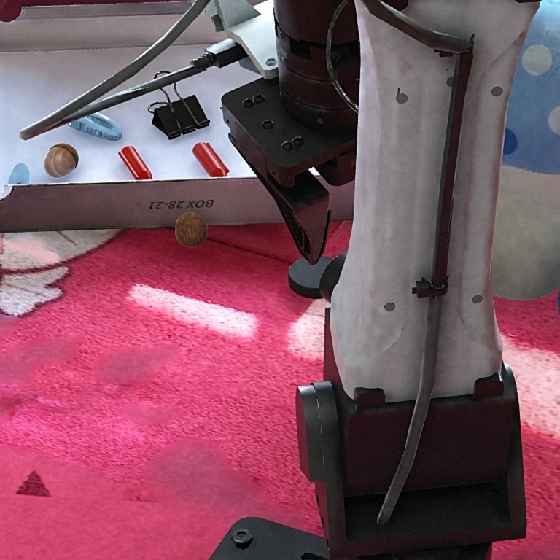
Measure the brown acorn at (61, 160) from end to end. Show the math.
Physical span ≈ 2.2 cm
Opposite edges: (51, 177), (71, 145)
Apparent span = √((71 - 51)² + (177 - 145)²) = 38 px
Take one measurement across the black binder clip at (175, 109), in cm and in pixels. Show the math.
Physical span ≈ 3.0 cm
Opposite edges: (152, 119), (198, 101)
Apparent span = √((198 - 152)² + (119 - 101)²) = 49 px
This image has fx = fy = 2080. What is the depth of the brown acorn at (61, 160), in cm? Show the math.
Depth = focal length × physical span / apparent span = 2080 × 2.2 / 38 = 120.4 cm
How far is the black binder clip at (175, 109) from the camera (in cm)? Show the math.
Depth = focal length × physical span / apparent span = 2080 × 3.0 / 49 = 127.3 cm
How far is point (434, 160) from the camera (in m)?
0.735
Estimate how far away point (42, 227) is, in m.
1.178
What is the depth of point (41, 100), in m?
1.289
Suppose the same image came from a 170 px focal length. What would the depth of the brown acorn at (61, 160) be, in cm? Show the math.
Depth = focal length × physical span / apparent span = 170 × 2.2 / 38 = 9.8 cm
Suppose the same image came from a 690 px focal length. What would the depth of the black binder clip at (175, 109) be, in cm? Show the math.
Depth = focal length × physical span / apparent span = 690 × 3.0 / 49 = 42.2 cm
